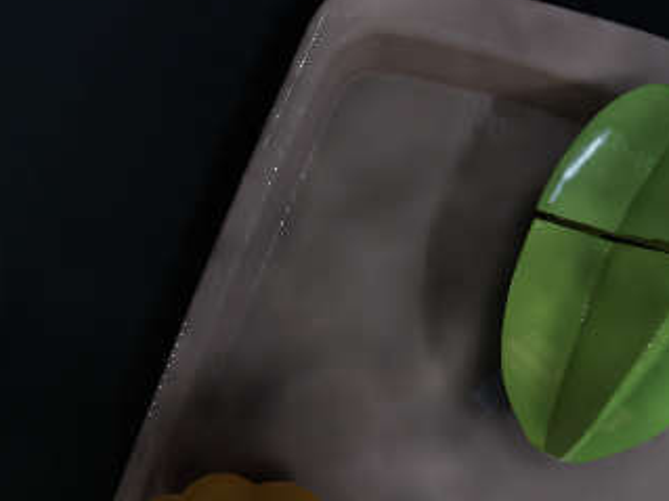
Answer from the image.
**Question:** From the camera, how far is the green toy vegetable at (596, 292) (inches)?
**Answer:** ~5.7 in

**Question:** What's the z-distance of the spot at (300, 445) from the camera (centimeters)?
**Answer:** ~16.9 cm

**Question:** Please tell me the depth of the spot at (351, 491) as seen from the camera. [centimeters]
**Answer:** ~17.2 cm

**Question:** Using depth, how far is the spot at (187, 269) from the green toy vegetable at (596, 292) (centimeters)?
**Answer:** ~8.7 cm

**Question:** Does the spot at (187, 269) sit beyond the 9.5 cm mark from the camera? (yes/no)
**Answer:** yes

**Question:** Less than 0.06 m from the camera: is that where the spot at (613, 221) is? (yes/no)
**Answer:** no

